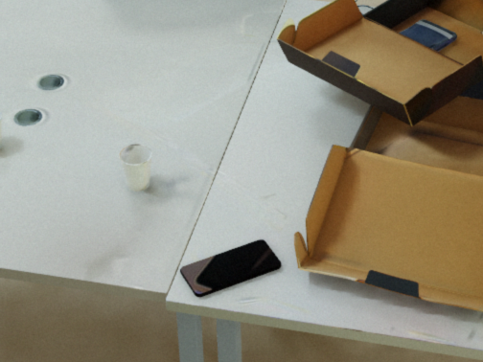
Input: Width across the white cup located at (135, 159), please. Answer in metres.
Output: 0.05
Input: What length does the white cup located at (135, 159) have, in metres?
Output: 0.09
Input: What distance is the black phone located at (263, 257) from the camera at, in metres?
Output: 2.28
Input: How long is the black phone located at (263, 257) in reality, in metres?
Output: 0.16
